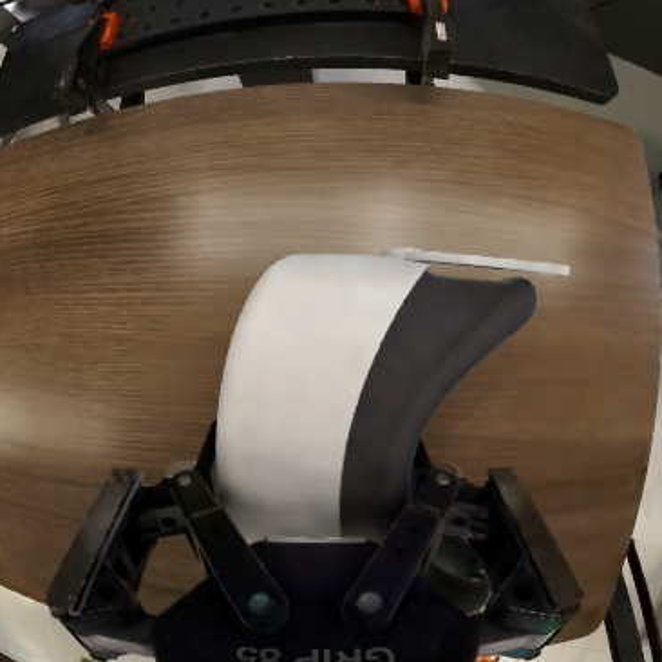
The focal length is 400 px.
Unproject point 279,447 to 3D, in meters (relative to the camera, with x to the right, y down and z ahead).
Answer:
(-0.017, 0.039, 0.130)

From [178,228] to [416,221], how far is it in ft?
0.518

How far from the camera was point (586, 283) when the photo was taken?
0.793ft

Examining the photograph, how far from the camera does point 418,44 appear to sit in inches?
9.54

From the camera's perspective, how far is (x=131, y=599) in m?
0.076

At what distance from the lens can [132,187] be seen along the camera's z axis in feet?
0.833

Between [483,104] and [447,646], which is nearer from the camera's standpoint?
[447,646]

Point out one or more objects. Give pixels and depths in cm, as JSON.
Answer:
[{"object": "headset", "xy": [406, 333], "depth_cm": 13.5}]

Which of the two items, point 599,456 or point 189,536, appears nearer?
point 189,536

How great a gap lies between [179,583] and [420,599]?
25.1 centimetres

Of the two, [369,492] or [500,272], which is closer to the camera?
[369,492]

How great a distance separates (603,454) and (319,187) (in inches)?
10.95

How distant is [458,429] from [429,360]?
13.3 cm

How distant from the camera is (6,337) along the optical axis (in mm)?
257

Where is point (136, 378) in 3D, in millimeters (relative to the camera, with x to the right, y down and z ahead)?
(-134, 32, 252)

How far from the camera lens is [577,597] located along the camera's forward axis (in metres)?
0.072

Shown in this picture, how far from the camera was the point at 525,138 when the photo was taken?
24.4 cm

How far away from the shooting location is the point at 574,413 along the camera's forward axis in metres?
0.241
